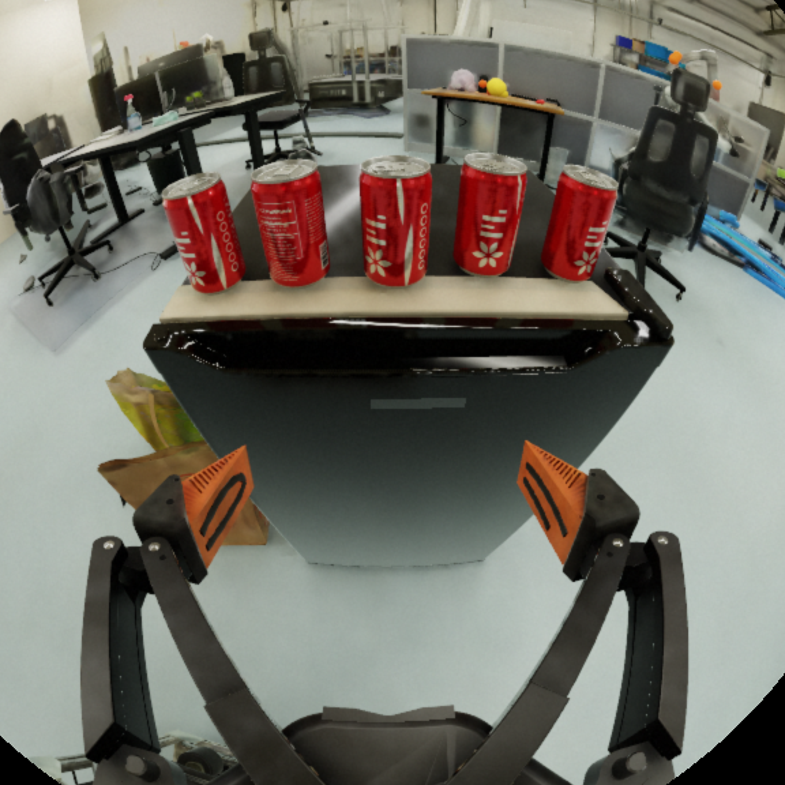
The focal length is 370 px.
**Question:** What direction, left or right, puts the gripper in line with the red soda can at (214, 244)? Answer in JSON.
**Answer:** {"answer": "left"}

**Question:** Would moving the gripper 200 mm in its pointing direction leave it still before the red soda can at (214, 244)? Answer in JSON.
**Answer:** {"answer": false}

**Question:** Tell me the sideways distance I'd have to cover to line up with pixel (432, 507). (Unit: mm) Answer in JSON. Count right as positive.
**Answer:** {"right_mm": 77}

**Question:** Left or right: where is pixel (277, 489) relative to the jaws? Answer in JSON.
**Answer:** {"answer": "left"}

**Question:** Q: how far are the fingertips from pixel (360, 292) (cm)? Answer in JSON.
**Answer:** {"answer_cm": 15.2}

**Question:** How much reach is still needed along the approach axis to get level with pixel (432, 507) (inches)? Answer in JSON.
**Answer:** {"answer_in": 9.2}

